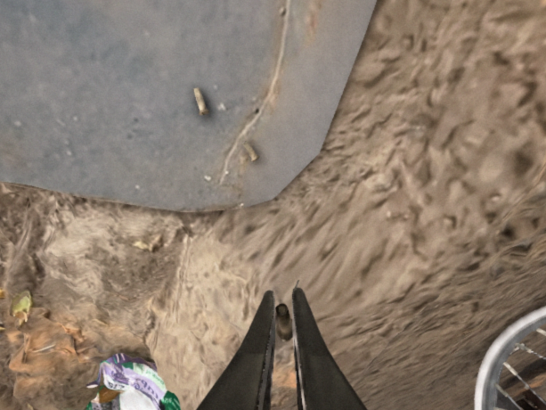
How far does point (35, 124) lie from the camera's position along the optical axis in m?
0.183

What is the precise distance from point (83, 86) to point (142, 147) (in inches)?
2.36

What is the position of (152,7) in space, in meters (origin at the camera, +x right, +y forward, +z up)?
(-0.092, 0.162, 0.151)

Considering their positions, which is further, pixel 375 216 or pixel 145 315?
pixel 145 315

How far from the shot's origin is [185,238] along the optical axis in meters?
0.262

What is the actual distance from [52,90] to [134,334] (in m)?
0.360

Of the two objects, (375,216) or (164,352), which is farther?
(164,352)

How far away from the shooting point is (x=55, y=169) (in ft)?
0.663

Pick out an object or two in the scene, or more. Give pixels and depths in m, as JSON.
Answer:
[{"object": "small metal fastener", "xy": [281, 329], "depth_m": 0.102}]

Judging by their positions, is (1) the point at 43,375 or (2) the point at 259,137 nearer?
(2) the point at 259,137

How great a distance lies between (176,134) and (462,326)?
436 mm

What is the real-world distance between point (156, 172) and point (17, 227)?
24.7 cm

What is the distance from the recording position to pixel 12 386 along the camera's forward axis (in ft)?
1.458

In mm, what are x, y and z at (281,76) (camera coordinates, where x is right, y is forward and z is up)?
(8, 197, 121)

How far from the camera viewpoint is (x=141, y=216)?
0.794ft

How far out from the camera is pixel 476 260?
0.196 m

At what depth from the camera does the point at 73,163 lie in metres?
0.202

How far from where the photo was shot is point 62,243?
258mm
